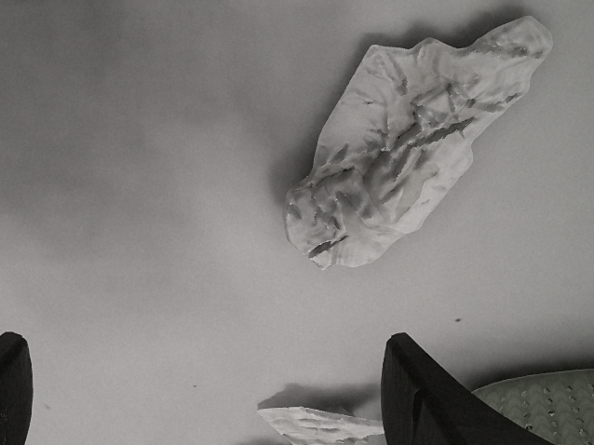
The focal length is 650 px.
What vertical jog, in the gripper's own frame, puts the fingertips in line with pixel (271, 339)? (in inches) Down by 2.0 inches.
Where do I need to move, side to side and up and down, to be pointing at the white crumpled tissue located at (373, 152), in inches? Right by 2.0 inches, up by 1.7 inches.
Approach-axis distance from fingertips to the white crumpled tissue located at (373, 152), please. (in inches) About 2.3 inches.
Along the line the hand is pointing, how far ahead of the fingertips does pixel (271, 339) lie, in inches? About 3.9 inches.
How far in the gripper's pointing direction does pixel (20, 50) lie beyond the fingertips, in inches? About 2.2 inches.
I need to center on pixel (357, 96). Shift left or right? Right.
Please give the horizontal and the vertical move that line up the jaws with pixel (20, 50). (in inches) Left by 2.1 inches, up by 2.9 inches.
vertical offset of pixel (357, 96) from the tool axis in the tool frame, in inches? Up by 2.4 inches.
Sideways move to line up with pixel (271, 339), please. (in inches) Right by 0.9 inches.
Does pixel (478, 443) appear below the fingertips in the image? Yes.
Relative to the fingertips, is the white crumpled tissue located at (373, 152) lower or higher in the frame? Higher.
